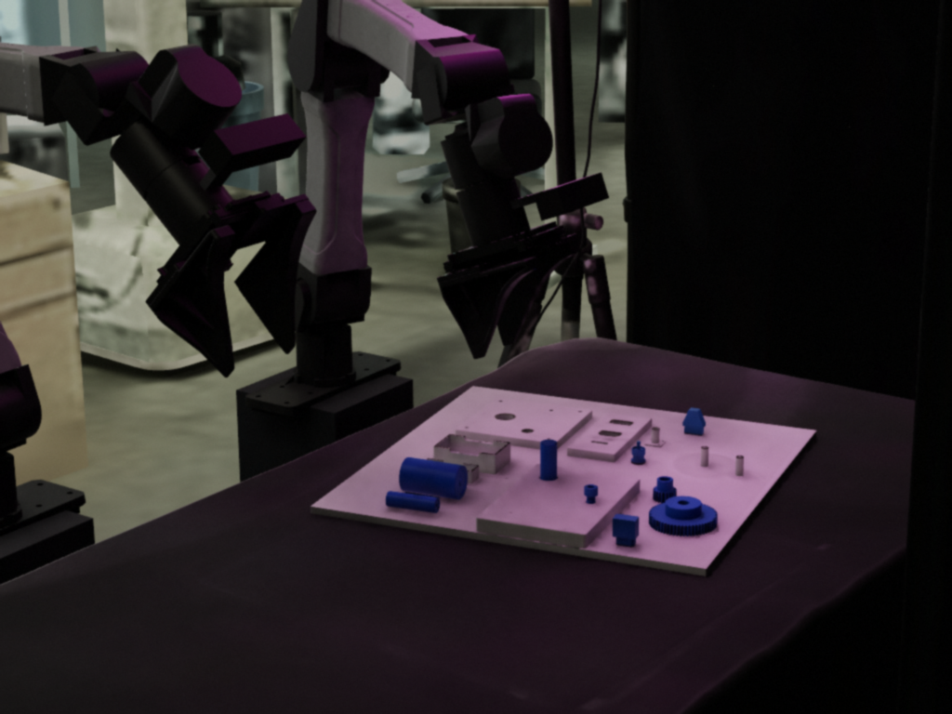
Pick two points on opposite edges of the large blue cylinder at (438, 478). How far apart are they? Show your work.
Physical size ≈ 6.5 cm
Edge pixels: (399, 473), (467, 483)
Apparent size = √((467 - 399)² + (483 - 473)²) = 69 px
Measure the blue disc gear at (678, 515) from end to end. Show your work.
Physical size ≈ 6.2 cm
Edge pixels: (648, 515), (717, 515)
Apparent size = 717 - 648 = 69 px
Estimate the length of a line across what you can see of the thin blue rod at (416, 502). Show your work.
Physical size ≈ 5.1 cm
Edge pixels: (385, 498), (439, 505)
Apparent size = √((439 - 385)² + (505 - 498)²) = 54 px
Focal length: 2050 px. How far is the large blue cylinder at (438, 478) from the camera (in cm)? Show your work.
Depth = focal length × physical size / apparent size = 2050 × 6.5 / 69 = 193.1 cm
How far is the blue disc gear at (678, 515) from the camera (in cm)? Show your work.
Depth = focal length × physical size / apparent size = 2050 × 6.2 / 69 = 184.2 cm
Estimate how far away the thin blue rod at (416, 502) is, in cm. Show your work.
Depth = focal length × physical size / apparent size = 2050 × 5.1 / 54 = 193.6 cm
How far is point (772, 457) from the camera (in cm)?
203.1
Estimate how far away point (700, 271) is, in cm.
335.1
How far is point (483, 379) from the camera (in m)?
2.307
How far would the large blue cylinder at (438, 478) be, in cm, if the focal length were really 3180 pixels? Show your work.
Depth = focal length × physical size / apparent size = 3180 × 6.5 / 69 = 299.6 cm
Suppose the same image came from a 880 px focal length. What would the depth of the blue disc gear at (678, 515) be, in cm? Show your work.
Depth = focal length × physical size / apparent size = 880 × 6.2 / 69 = 79.1 cm
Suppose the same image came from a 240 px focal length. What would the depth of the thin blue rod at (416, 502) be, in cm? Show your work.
Depth = focal length × physical size / apparent size = 240 × 5.1 / 54 = 22.7 cm
